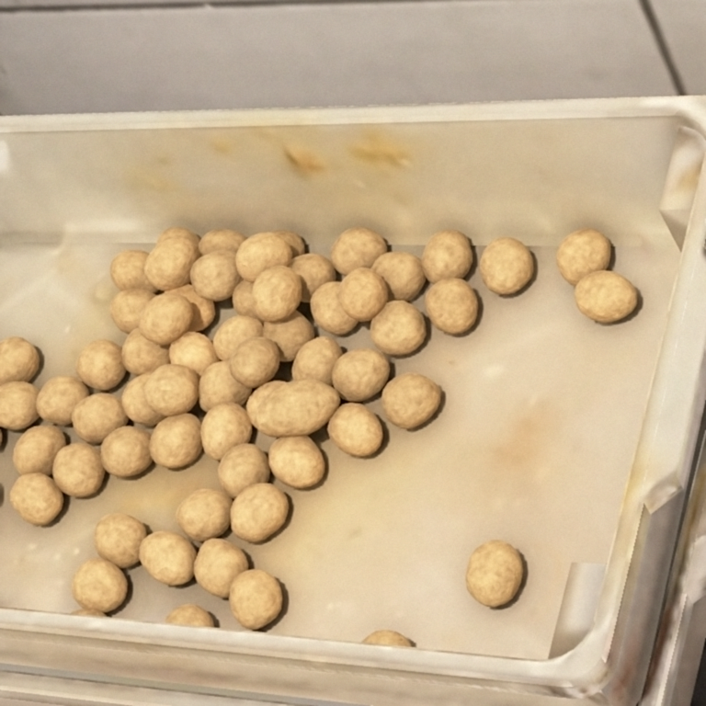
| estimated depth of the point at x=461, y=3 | 1.3 m. |
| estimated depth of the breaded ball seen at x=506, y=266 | 1.2 m. |
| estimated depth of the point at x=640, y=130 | 1.1 m. |
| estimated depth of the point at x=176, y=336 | 1.3 m. |
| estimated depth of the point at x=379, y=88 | 1.4 m. |
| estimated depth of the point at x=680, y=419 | 1.0 m. |
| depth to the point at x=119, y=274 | 1.3 m. |
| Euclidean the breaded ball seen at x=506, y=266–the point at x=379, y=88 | 0.2 m. |
